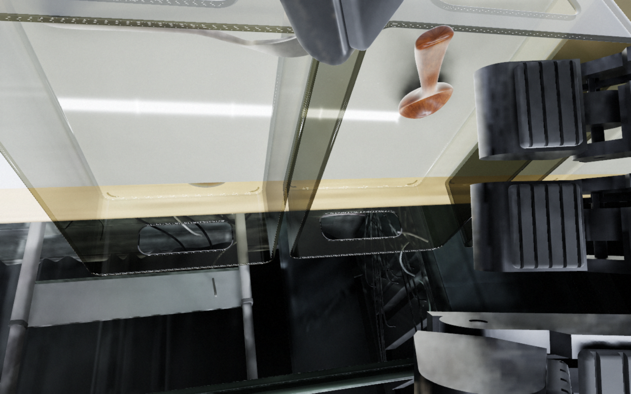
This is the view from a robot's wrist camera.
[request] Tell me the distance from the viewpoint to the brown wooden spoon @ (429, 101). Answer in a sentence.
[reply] Its depth is about 0.344 meters.
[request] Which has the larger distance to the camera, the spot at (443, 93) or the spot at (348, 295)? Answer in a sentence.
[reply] The spot at (348, 295) is further.
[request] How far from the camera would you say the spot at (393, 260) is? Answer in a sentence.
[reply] I'd estimate 1.669 meters.
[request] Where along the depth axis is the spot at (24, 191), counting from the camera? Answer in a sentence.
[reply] The camera is 0.407 meters from the spot at (24, 191).
